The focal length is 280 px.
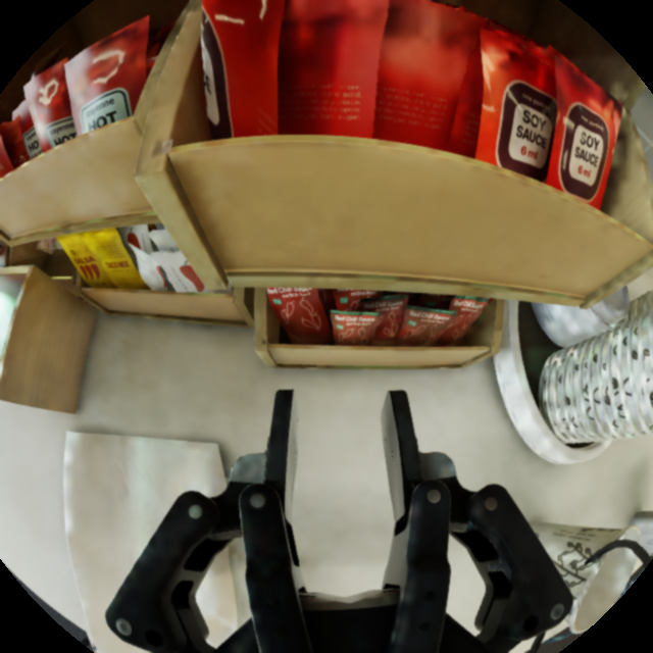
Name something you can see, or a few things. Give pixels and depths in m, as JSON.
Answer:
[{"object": "chili sachet", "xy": [348, 323], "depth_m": 0.153}, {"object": "pepper sachet", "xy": [144, 261], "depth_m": 0.140}, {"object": "soy sauce sachet", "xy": [581, 167], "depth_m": 0.054}]

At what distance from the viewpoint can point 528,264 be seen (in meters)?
0.07

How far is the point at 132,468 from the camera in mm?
170

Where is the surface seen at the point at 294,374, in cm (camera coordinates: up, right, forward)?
(-3.7, -2.5, 20.8)

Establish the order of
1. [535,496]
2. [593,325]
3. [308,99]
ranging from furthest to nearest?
[535,496], [593,325], [308,99]

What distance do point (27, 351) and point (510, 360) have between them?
390 mm

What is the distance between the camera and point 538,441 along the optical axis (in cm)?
17.0

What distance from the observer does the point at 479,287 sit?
0.271 feet

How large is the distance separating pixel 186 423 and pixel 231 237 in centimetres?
18.3

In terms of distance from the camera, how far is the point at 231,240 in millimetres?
65

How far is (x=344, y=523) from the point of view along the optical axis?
171mm

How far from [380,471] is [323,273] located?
169mm

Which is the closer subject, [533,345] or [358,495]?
[358,495]

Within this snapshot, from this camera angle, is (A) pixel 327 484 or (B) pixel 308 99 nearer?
(B) pixel 308 99

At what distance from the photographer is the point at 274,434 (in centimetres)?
8.5

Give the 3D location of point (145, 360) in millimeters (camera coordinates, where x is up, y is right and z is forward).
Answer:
(-30, -158, 204)

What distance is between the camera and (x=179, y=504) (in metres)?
0.06

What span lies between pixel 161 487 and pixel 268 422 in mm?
109
